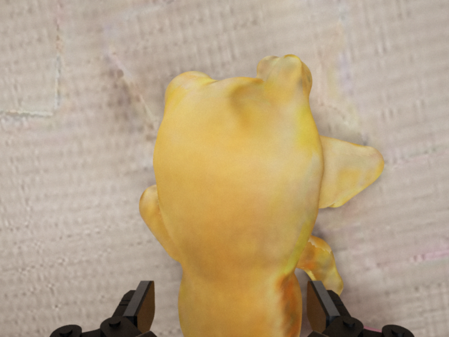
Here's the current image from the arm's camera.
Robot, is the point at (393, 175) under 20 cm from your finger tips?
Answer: Yes.
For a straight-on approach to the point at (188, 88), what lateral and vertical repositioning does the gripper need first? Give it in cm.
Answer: Left: 2.7 cm and up: 11.7 cm.
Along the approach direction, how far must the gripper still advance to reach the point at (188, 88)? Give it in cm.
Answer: 3.8 cm.
